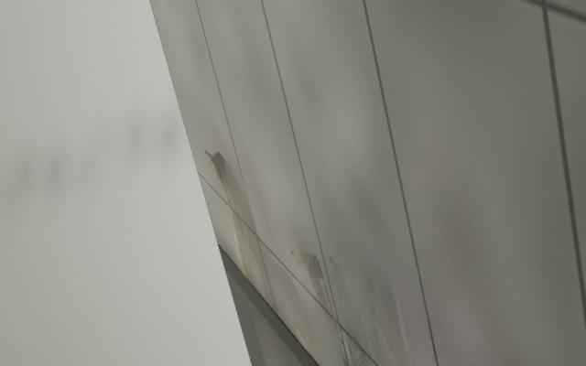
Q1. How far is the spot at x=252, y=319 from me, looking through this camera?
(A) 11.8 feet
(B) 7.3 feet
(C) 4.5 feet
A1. B

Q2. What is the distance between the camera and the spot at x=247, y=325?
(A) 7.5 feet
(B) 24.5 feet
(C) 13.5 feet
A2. A

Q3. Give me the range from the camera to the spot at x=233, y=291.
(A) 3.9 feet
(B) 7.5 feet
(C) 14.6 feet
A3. B

